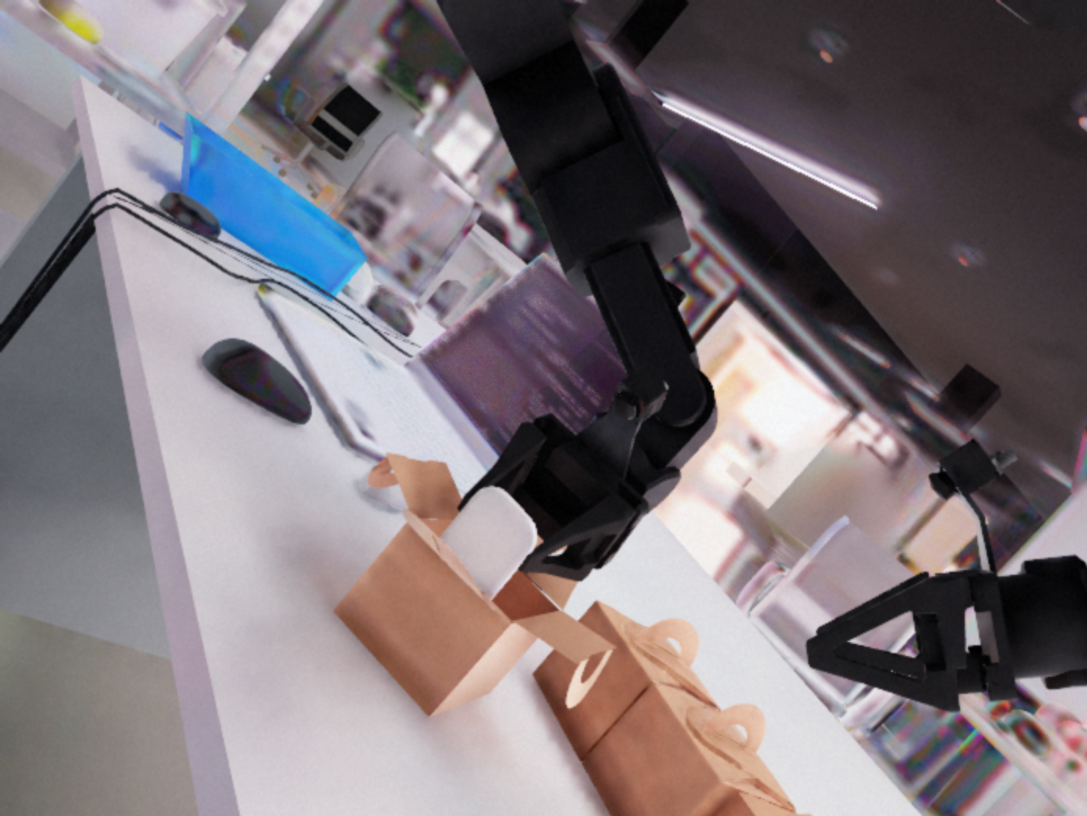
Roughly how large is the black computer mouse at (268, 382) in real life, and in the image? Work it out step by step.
Physical size ≈ 10.2 cm
Edge pixels: (210, 346), (311, 409)
Size in the image = √((311 − 210)² + (409 − 346)²) = 119 px
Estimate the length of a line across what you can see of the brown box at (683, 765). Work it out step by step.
Physical size ≈ 12.9 cm
Edge pixels: (604, 803), (765, 728)
Size in the image = √((765 − 604)² + (803 − 728)²) = 178 px
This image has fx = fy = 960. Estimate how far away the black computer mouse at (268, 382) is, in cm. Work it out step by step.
Depth = focal length × physical size ÷ size in the image = 960 × 10.2 ÷ 119 = 82.3 cm
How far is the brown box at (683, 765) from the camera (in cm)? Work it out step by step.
Depth = focal length × physical size ÷ size in the image = 960 × 12.9 ÷ 178 = 69.6 cm
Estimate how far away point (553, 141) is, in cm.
77.5
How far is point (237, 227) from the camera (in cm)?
131.9
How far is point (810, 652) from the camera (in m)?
0.521
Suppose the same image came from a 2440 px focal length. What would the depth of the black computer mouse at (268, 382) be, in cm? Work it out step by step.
Depth = focal length × physical size ÷ size in the image = 2440 × 10.2 ÷ 119 = 209.1 cm
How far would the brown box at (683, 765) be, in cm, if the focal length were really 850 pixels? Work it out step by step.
Depth = focal length × physical size ÷ size in the image = 850 × 12.9 ÷ 178 = 61.6 cm
